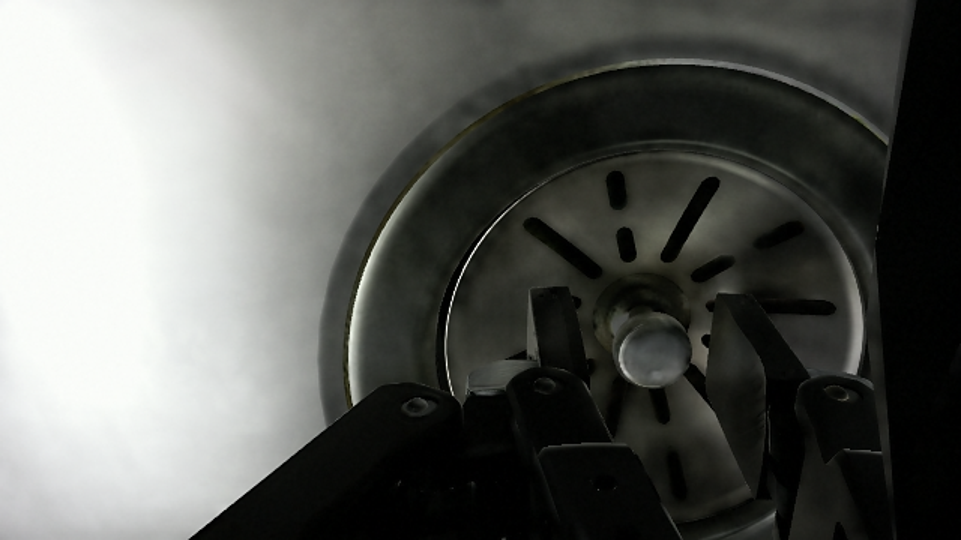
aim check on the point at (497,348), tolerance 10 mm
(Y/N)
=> N
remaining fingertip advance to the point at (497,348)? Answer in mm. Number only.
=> 9
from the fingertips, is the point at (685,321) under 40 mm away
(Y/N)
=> Y
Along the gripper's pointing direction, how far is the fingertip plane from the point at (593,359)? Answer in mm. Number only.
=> 17
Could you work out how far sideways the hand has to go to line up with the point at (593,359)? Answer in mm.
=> left: 6
